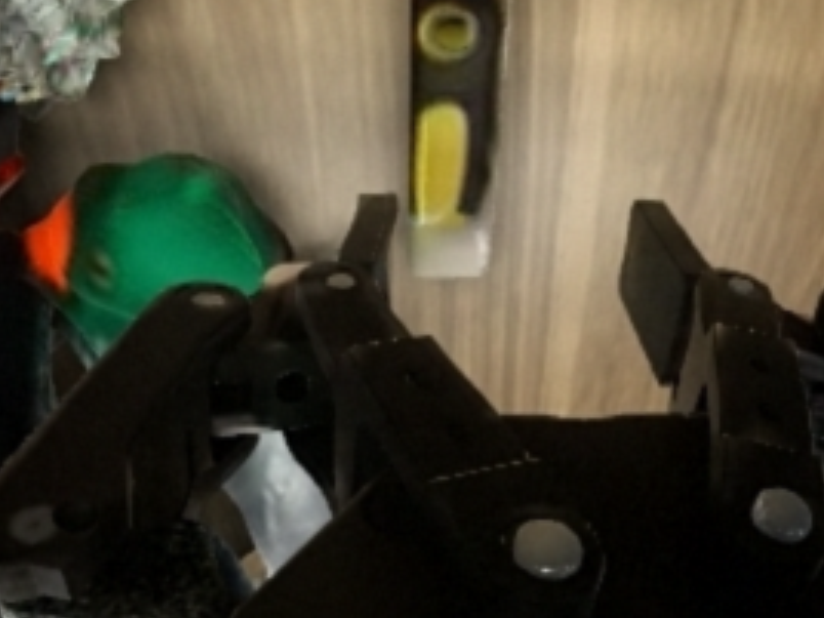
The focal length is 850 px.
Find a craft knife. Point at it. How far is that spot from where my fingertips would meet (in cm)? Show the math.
Where the fingertips would meet: pixel (502, 230), depth ≈ 16.9 cm
Craft knife: pixel (478, 7), depth ≈ 21.3 cm
Forward = object depth - fingertip depth = 21.3 - 16.9 = 4.4 cm
Right of the fingertips ≈ 0.5 cm
Down from the fingertips ≈ -5.9 cm
Total distance = √(forward² + right² + down²) = √(4.4² + 0.5² + (-5.9)²) = 7.4 cm
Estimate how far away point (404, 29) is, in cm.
23.3
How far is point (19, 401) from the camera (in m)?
0.228
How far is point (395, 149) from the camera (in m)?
0.258
